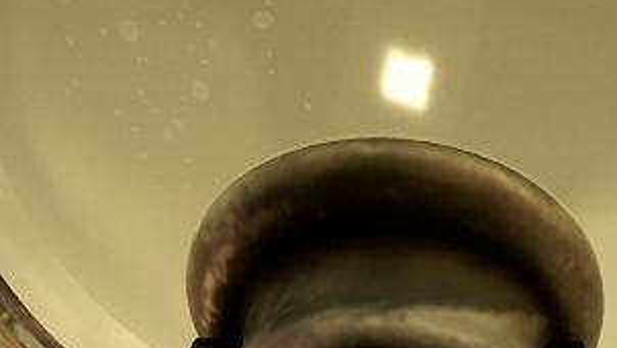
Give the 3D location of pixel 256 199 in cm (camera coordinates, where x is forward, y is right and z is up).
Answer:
(9.6, -0.6, -0.3)

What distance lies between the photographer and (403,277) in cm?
8.8

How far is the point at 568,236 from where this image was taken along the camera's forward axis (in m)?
0.09

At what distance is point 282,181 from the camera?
0.09 metres

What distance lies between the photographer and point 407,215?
0.09m

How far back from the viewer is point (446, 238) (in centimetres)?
9.0

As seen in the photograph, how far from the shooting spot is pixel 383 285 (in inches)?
3.41

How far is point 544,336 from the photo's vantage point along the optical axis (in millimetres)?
96

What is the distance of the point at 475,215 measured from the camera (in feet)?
0.29

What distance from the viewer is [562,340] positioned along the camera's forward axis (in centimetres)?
9.7
